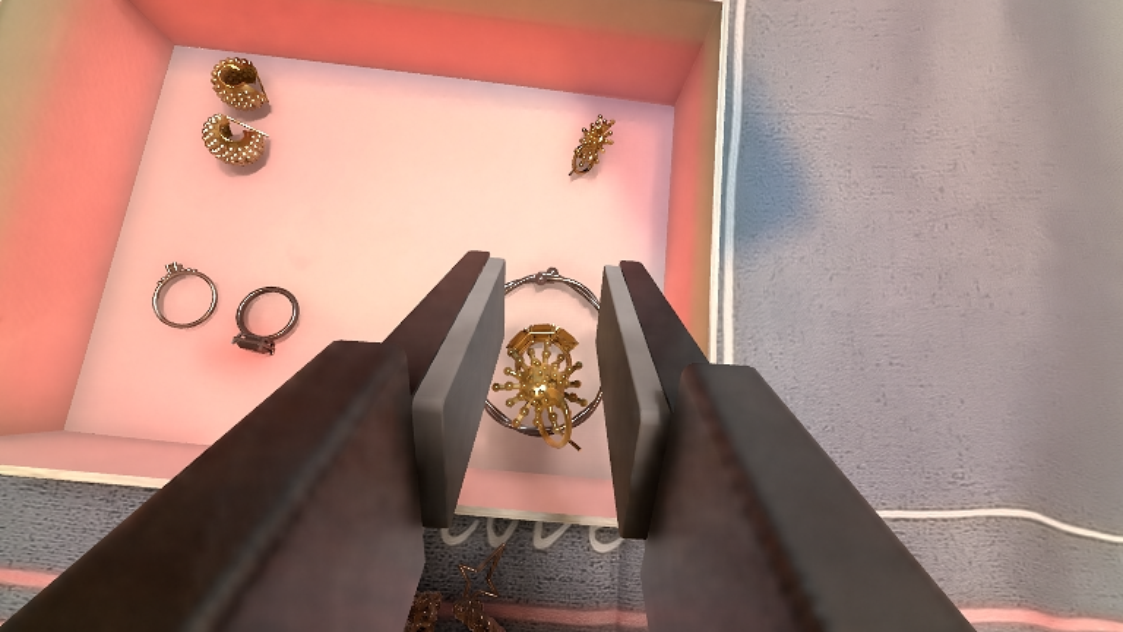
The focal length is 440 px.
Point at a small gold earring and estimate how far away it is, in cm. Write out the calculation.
Location: (243, 72)
Edge pixels: (216, 93), (258, 76)
Apparent size = sqrt((258 - 216)**2 + (93 - 76)**2) = 45 px
Real size ~ 1.6 cm
Distance from the camera = focal length * real size / apparent size = 440 * 1.6 / 45 = 15.6 cm
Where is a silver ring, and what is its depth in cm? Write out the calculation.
Location: (255, 345)
Edge pixels: (251, 351), (279, 286)
Apparent size = sqrt((279 - 251)**2 + (351 - 286)**2) = 71 px
Real size ~ 2.4 cm
Distance from the camera = focal length * real size / apparent size = 440 * 2.4 / 71 = 14.9 cm
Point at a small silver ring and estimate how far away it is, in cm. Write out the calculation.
Location: (179, 268)
Edge pixels: (158, 285), (213, 313)
Apparent size = sqrt((213 - 158)**2 + (313 - 285)**2) = 62 px
Real size ~ 2.1 cm
Distance from the camera = focal length * real size / apparent size = 440 * 2.1 / 62 = 14.9 cm
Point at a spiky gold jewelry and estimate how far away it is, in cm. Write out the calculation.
Location: (541, 389)
Edge pixels: (535, 427), (546, 339)
Apparent size = sqrt((546 - 535)**2 + (427 - 339)**2) = 89 px
Real size ~ 1.9 cm
Distance from the camera = focal length * real size / apparent size = 440 * 1.9 / 89 = 9.4 cm
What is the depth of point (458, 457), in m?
0.052
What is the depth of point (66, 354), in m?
0.145
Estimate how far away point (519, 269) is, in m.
0.164
